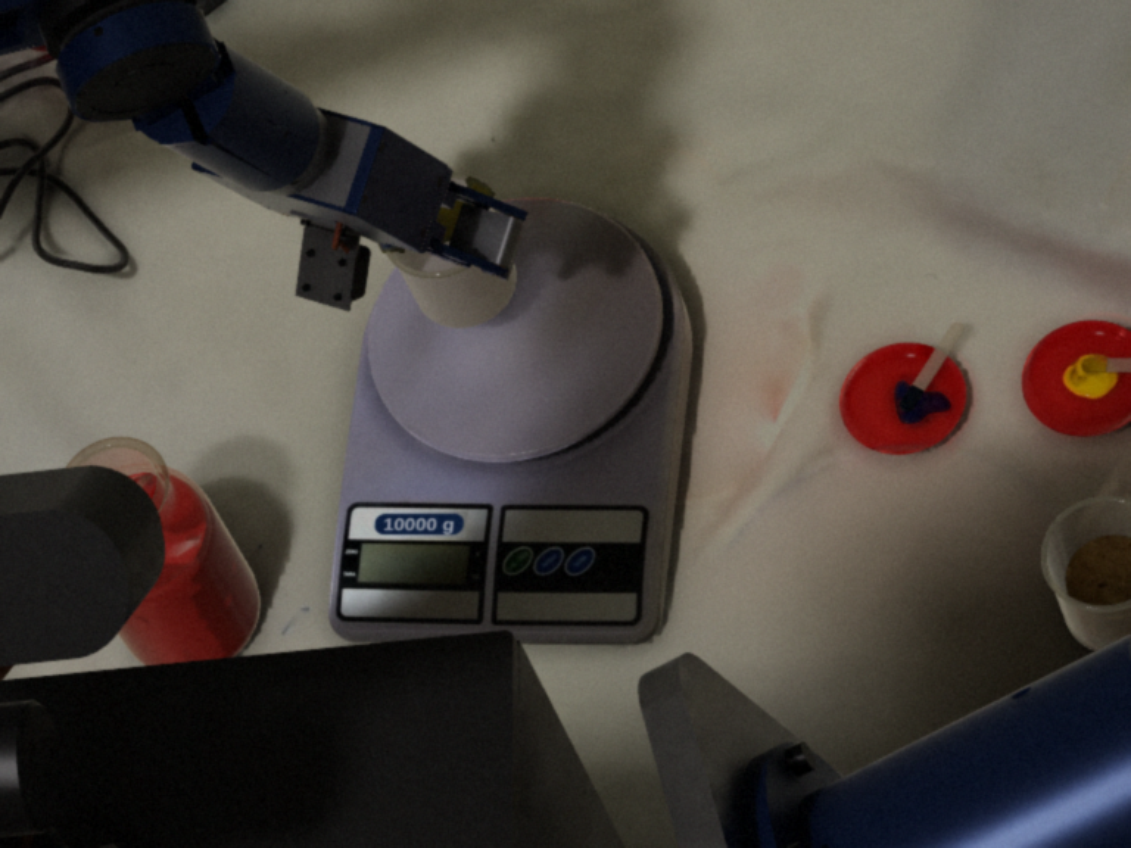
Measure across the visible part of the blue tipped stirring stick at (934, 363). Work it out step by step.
True size ≈ 5.1 cm
Edge pixels: (903, 410), (961, 323)
Size in pixels = sqrt((961 - 903)^2 + (410 - 323)^2) = 105 px
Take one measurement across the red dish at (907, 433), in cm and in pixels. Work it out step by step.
True size ≈ 6.0 cm
Edge pixels: (839, 398), (965, 398)
Size in pixels = 965 - 839 = 126 px
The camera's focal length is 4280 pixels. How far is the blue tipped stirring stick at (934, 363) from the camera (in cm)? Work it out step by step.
Distance = focal length * true size / size in pixels = 4280 * 5.1 / 105 = 207.9 cm
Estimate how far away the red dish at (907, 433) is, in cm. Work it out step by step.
Distance = focal length * true size / size in pixels = 4280 * 6.0 / 126 = 203.8 cm
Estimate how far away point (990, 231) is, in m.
2.038
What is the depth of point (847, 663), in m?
1.953
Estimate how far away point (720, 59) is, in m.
2.130
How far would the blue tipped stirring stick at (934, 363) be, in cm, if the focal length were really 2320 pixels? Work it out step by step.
Distance = focal length * true size / size in pixels = 2320 * 5.1 / 105 = 112.7 cm
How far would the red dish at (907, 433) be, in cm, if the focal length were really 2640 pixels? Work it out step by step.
Distance = focal length * true size / size in pixels = 2640 * 6.0 / 126 = 125.7 cm
